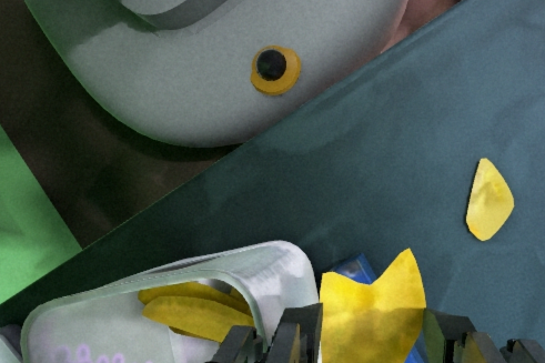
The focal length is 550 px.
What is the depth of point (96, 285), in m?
0.411
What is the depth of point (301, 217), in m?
0.383
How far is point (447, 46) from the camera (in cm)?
35.4
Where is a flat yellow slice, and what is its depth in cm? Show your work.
Pixel: (493, 188)
Endpoints: (482, 240), (499, 172)
Apparent size = √((499 − 482)² + (240 − 172)²) = 70 px
Actual size ≈ 4.6 cm
Distance from the camera = focal length × actual size ÷ apparent size = 550 × 4.6 ÷ 70 = 36.1 cm
